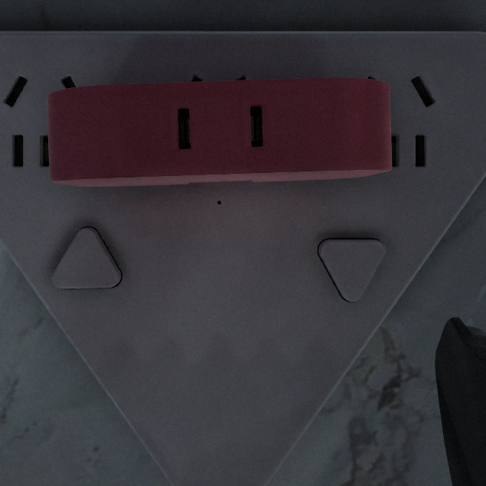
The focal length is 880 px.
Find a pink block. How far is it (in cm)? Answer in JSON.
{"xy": [240, 125], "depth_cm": 15.4}
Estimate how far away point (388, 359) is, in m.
0.261
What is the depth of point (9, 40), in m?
0.212
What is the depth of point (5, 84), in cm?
21.2
